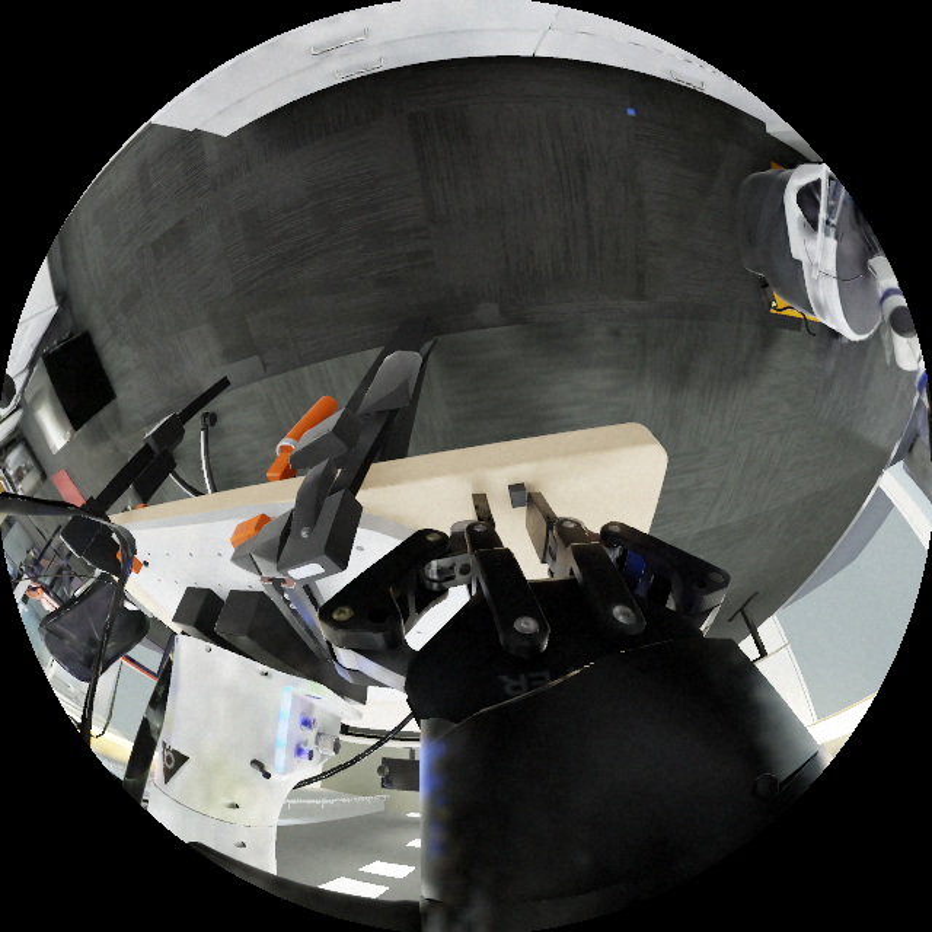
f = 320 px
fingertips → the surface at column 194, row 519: 8.6 in
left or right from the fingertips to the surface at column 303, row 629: Left
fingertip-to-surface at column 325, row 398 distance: 7.9 in
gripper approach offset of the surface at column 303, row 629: 0.5 in
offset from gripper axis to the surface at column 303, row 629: Left 5.8 in and down 4.3 in
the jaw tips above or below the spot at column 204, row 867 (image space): Above
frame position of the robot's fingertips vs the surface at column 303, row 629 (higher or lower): Higher
